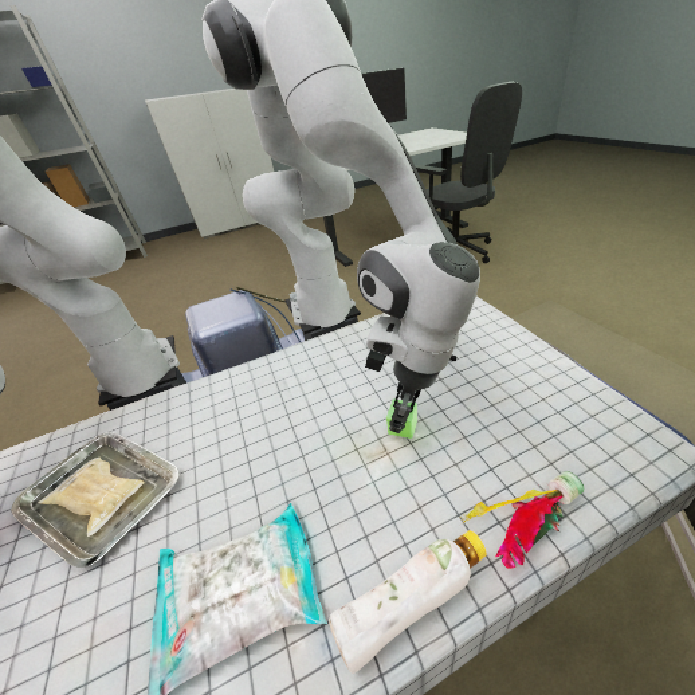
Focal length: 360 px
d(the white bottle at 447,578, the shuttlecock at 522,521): 14.3 centimetres.
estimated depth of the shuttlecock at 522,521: 49.4 centimetres.
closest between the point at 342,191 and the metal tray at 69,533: The metal tray at 69,533.
